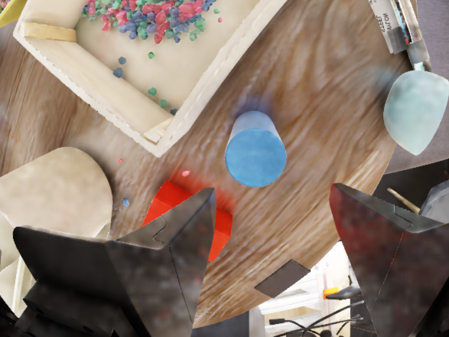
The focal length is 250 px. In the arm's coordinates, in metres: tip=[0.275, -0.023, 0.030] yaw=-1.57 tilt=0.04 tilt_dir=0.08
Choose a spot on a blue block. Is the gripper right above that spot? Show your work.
Blue block: at (249, 151)
Going straight down, the gripper lands at: (264, 149)
Error right in the picture: about -0.011 m
Error up in the picture: about 0.017 m
Picture right, in the arm's axes = (cos(yaw), sin(yaw)) = (cos(-1.57), sin(-1.57)) = (0.001, -1.000)
Picture up, in the arm's axes = (-sin(yaw), cos(yaw)) = (1.000, 0.001)
Move = error right * picture right + error up * picture up = -0.011 * (0.001, -1.000) + 0.017 * (1.000, 0.001) = (0.017, 0.011) m
Goal = tip + move = (0.275, -0.023) + (0.017, 0.011) = (0.292, -0.012) m
Length of the move = sqrt(0.017^2 + 0.011^2) = 0.02025 m
Lined up (within 0.02 m)? 0.02025 >= 0.02, so no
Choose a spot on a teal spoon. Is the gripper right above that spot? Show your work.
Teal spoon: at (416, 94)
Going straight down, the gripper lands at: (264, 149)
Error right in the picture: about 0.089 m
Error up in the picture: about 0.045 m
Picture right, in the arm's axes = (cos(yaw), sin(yaw)) = (cos(-1.57), sin(-1.57)) = (0.001, -1.000)
Picture up, in the arm's axes = (-sin(yaw), cos(yaw)) = (1.000, 0.001)
Move = error right * picture right + error up * picture up = 0.089 * (0.001, -1.000) + 0.045 * (1.000, 0.001) = (0.045, -0.089) m
Goal = tip + move = (0.275, -0.023) + (0.045, -0.089) = (0.320, -0.112) m
Length of the move = sqrt(0.045^2 + (-0.089)^2) = 0.100 m
Lined up (within 0.02 m)? 0.100 >= 0.02, so no
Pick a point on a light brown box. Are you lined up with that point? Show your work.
Light brown box: at (136, 14)
Going straight down, the gripper lands at: (264, 149)
Error right in the picture: about -0.086 m
Error up in the picture: about 0.100 m
Picture right, in the arm's axes = (cos(yaw), sin(yaw)) = (cos(-1.57), sin(-1.57)) = (0.001, -1.000)
Picture up, in the arm's axes = (-sin(yaw), cos(yaw)) = (1.000, 0.001)
Move = error right * picture right + error up * picture up = -0.086 * (0.001, -1.000) + 0.100 * (1.000, 0.001) = (0.100, 0.086) m
Goal = tip + move = (0.275, -0.023) + (0.100, 0.086) = (0.375, 0.063) m
Length of the move = sqrt(0.100^2 + 0.086^2) = 0.132 m
Lined up (within 0.02 m)? 0.132 >= 0.02, so no
